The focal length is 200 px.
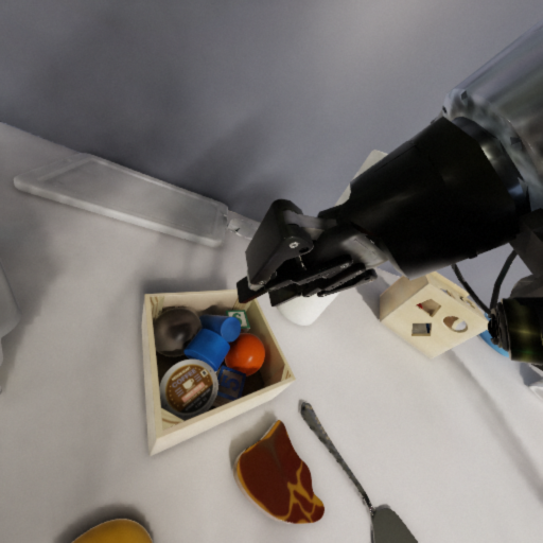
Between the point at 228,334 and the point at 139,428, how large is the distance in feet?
0.364

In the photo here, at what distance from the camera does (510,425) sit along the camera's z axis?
421 mm

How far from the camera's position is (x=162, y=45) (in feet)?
1.209

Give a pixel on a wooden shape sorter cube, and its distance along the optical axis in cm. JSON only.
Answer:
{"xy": [444, 305], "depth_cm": 41.7}

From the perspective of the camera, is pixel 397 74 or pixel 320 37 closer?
pixel 320 37

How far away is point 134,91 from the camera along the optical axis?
0.406 m

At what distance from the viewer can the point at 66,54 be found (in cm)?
36.7

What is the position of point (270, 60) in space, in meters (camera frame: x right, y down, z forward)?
(-0.001, -0.412, 0.392)

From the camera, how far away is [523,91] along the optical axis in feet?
0.225

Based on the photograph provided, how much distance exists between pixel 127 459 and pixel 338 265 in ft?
0.760

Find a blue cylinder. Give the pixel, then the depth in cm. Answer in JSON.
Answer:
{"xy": [219, 323], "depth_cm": 22.8}

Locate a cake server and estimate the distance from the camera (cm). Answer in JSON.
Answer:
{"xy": [383, 519], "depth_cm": 20.9}

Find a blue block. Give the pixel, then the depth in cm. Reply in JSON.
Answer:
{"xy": [210, 346], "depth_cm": 20.7}

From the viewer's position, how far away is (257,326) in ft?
0.886

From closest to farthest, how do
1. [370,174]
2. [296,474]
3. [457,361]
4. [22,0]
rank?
1. [370,174]
2. [296,474]
3. [22,0]
4. [457,361]

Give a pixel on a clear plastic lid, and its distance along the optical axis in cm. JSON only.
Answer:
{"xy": [92, 173], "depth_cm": 41.1}

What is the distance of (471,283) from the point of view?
872mm

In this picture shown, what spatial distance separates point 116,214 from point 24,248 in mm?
130

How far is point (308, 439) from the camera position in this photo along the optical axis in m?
0.236

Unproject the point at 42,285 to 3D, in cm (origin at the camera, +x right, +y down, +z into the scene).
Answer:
(-26.5, 1.7, 23.2)

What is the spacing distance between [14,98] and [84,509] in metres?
0.690

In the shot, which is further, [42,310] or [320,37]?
[320,37]

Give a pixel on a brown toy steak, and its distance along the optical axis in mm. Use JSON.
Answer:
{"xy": [263, 473], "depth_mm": 187}
